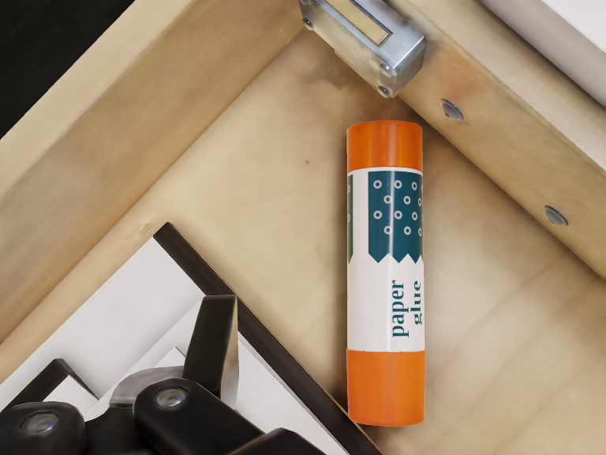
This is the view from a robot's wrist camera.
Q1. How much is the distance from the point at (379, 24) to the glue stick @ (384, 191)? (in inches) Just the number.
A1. 2.4

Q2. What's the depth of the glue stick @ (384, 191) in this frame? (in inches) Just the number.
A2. 9.3

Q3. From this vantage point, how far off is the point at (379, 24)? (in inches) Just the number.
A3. 7.7

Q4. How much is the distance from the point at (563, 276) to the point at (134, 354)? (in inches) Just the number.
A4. 6.3

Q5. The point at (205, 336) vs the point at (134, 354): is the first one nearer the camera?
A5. Yes.

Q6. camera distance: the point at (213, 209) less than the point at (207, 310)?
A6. No.

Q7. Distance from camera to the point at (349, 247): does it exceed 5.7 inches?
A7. Yes.

